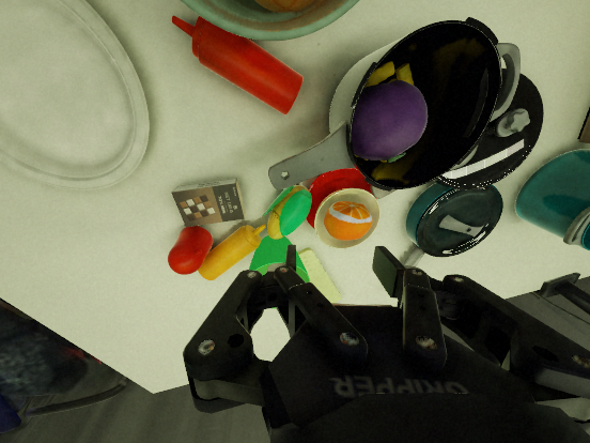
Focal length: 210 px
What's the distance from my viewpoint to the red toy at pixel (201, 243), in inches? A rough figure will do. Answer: Around 10 inches.
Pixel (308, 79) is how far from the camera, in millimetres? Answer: Estimated at 216 millimetres.
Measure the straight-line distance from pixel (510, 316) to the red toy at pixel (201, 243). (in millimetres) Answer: Just about 265 millimetres.
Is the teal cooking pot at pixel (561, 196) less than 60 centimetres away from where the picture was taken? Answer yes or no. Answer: yes
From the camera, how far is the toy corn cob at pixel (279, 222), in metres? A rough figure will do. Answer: 0.24 metres from the camera.
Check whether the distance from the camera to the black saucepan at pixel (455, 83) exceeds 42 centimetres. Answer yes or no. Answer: no
